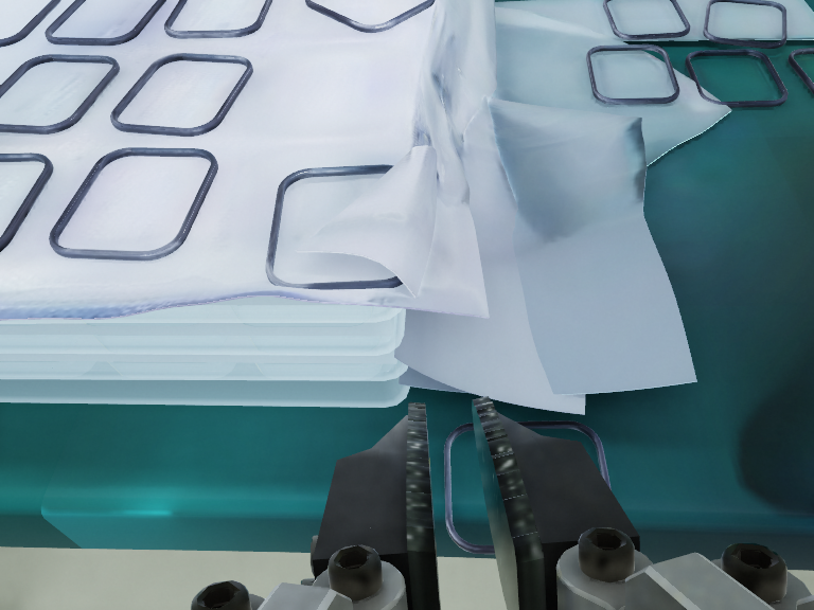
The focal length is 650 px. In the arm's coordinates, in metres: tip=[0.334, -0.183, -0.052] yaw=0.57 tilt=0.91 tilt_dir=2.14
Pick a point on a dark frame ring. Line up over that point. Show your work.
Dark frame ring: pixel (448, 504)
Spot straight below the gripper: (451, 507)
Gap right in the picture ≈ -0.001 m
Gap up in the picture ≈ 0.001 m
Picture right, in the arm's axes = (cos(yaw), sin(yaw)) = (cos(0.57), sin(0.57)) = (0.842, 0.540)
Picture up, in the arm's axes = (-sin(yaw), cos(yaw)) = (-0.540, 0.842)
Move = gap right × picture right + gap up × picture up = -0.001 × (0.842, 0.540) + 0.001 × (-0.540, 0.842) = (-0.001, 0.000) m
Goal = tip + move = (0.334, -0.183) + (-0.001, 0.000) = (0.333, -0.183) m
Distance to move = √((-0.001)² + 0.000²) = 0.001 m
Lined up before the move (within 0.02 m)? 0.001 < 0.02, so yes
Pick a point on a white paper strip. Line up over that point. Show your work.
White paper strip: pixel (580, 10)
Spot straight below the gripper: (451, 507)
Gap right in the picture ≈ 0.090 m
Gap up in the picture ≈ 0.257 m
Picture right, in the arm's axes = (cos(yaw), sin(yaw)) = (cos(0.57), sin(0.57)) = (0.842, 0.540)
Picture up, in the arm's axes = (-sin(yaw), cos(yaw)) = (-0.540, 0.842)
Move = gap right × picture right + gap up × picture up = 0.090 × (0.842, 0.540) + 0.257 × (-0.540, 0.842) = (-0.063, 0.265) m
Goal = tip + move = (0.334, -0.183) + (-0.063, 0.265) = (0.271, 0.082) m
Distance to move = √((-0.063)² + 0.265²) = 0.272 m
Lined up before the move (within 0.02 m)? 0.272 ≥ 0.02, so no
